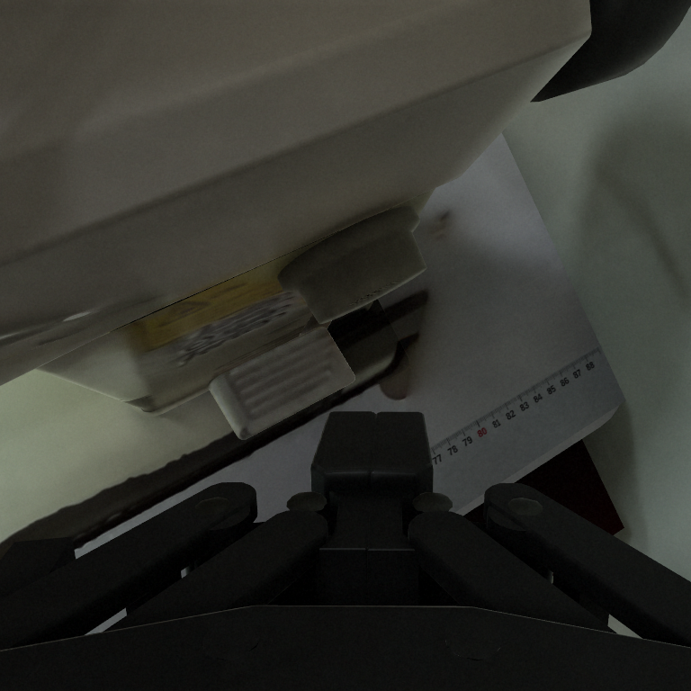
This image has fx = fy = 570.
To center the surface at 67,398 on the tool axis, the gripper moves 14.9 centimetres left and 5.1 centimetres down.
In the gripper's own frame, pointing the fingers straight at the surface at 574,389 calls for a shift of 10.8 centimetres right and 7.1 centimetres down.
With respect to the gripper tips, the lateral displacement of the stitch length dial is 1.2 centimetres left.
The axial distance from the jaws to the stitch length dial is 7.4 centimetres.
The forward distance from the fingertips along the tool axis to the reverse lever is 12.3 centimetres.
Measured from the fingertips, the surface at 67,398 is 22.7 centimetres away.
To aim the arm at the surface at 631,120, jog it 10.8 centimetres right and 7.2 centimetres up.
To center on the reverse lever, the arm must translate left.
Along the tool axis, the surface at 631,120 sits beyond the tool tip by 18.7 centimetres.
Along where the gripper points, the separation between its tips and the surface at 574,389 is 23.0 centimetres.
